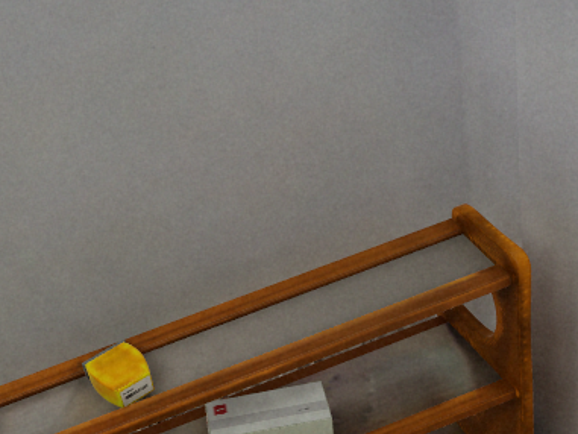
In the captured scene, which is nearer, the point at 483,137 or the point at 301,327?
the point at 301,327

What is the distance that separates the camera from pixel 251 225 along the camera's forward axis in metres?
1.05

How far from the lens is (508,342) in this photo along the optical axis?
38.98 inches

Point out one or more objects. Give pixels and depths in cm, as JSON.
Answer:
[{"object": "white cardboard box", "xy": [287, 424], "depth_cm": 97.2}, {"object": "small yellow box", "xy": [109, 371], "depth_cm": 88.1}]

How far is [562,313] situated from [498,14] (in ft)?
0.93

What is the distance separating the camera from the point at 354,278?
38.22 inches

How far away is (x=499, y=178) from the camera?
3.578 feet

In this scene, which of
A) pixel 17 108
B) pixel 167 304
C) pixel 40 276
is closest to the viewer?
pixel 17 108

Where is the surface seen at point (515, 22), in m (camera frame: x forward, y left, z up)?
(0.948, -0.197, 0.171)

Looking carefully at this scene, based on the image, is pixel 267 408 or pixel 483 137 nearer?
pixel 267 408

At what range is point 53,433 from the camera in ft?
2.83

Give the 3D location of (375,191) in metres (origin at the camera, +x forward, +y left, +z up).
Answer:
(1.094, -0.087, 0.026)

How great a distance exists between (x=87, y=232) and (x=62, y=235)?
2.3 centimetres

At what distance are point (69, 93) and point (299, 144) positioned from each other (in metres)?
0.24

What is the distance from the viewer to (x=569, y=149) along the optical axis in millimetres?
904

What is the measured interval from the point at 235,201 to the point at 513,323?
28.1 cm

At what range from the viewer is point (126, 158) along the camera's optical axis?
0.96 metres

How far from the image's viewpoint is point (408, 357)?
1072mm
